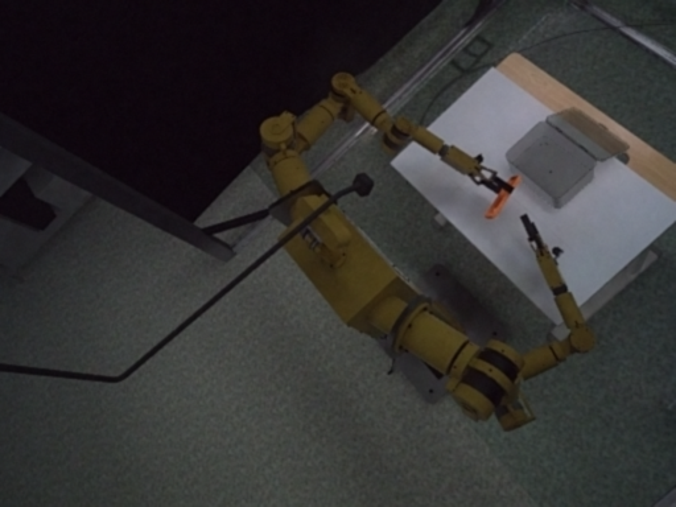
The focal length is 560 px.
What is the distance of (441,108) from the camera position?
273.7 centimetres

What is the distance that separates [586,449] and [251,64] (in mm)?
2040

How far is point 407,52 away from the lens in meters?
2.908

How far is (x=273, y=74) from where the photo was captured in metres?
2.517

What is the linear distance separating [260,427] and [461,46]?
2.096 metres

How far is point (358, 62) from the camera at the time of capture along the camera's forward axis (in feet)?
9.120

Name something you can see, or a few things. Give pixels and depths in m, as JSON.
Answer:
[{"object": "transparent grey box", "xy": [557, 176], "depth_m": 1.794}]

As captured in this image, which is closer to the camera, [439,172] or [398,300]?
[398,300]

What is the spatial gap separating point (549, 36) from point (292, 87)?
124.0cm

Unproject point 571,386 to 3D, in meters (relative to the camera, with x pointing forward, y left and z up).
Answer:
(2.174, -0.907, -0.516)

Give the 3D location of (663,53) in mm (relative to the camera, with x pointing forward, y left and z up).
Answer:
(2376, -1384, 851)

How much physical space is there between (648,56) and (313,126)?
5.428ft

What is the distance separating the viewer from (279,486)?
8.168 feet

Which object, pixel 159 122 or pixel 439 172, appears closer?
pixel 439 172

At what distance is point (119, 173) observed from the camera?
232.9cm

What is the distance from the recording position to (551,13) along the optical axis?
2.667 meters

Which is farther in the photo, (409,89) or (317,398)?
(409,89)

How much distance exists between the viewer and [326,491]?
7.891ft
